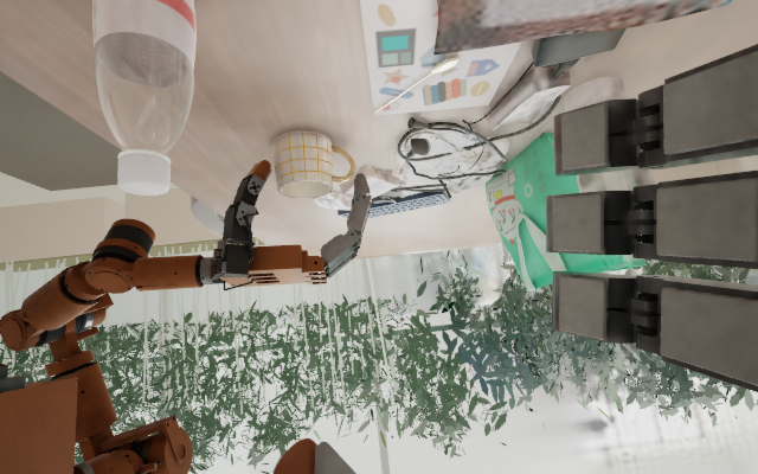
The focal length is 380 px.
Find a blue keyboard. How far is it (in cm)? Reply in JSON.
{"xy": [380, 210], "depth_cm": 95.6}
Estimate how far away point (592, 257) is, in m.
0.587
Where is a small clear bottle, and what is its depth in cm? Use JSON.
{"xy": [143, 69], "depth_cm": 23.3}
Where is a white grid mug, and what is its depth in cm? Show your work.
Position in the image: (307, 149)
Edge pixels: (274, 168), (352, 159)
Span in the image = √((352 − 274)² + (168 − 159)²) = 79 px
Real span ≈ 11.5 cm
Depth = focal length × real span / span in the image = 380 × 11.5 / 79 = 55.3 cm
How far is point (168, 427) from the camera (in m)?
0.737
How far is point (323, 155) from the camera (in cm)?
55.1
